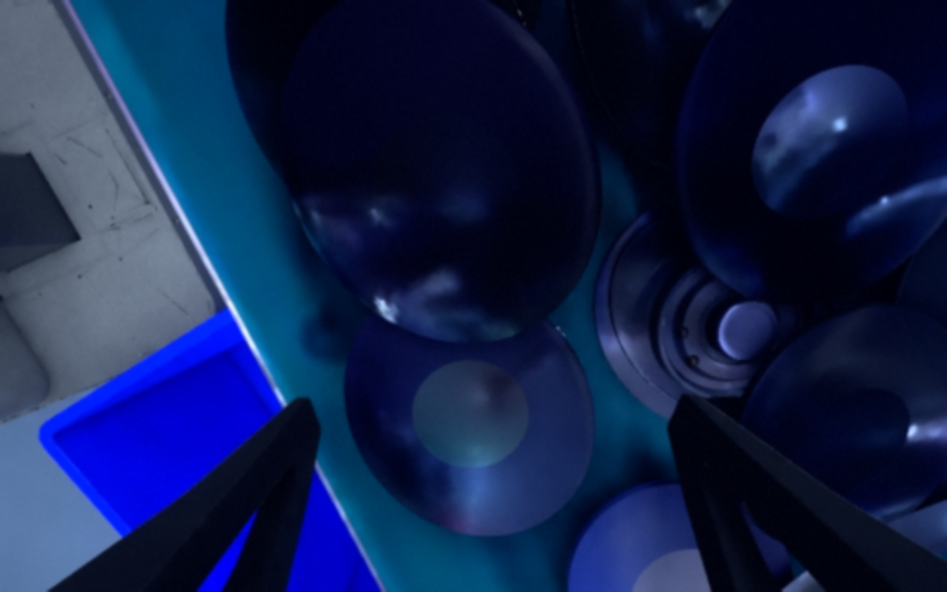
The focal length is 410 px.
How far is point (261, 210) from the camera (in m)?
0.120
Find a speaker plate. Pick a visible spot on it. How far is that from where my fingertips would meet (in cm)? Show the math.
Where the fingertips would meet: at (492, 412), depth ~ 10.1 cm
Speaker plate: at (432, 437), depth ~ 11.8 cm
Ahead = object depth - fingertip depth = 11.8 - 10.1 = 1.7 cm
Right of the fingertips ~ -1.6 cm
Down from the fingertips ~ 1.2 cm
Total distance = sqrt(ahead**2 + right**2 + down**2) = sqrt(1.7**2 + (-1.6)**2 + 1.2**2) = 2.6 cm
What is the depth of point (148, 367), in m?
0.492
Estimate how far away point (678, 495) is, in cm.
12.0
